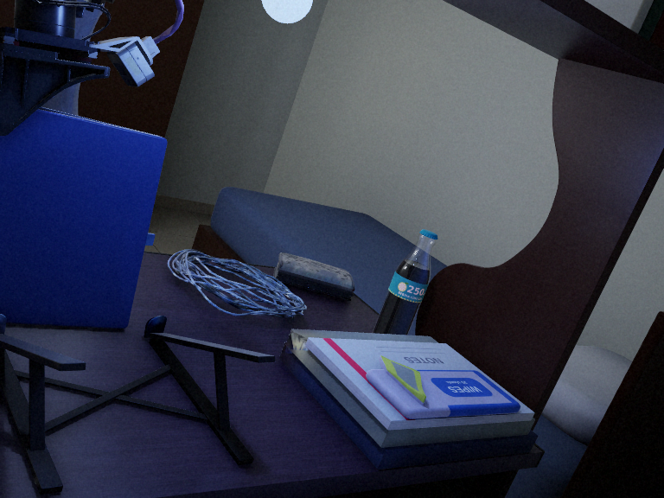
Need depth of the glass cola bottle at (408, 300) from the camera. I need it in millimetres. Digits only.
=> 1014
I want to know how far the black laptop stand at (31, 439) is from the camera. I need it in millimetres. Digits only.
=> 548
Is the spot at (194, 287) farther from the camera than the wipes packet at (444, 401), or is it the other way around?
=> spot at (194, 287)
How far does the camera sit from the spot at (126, 450)? I need it in millimetres. Digits only.
=> 599
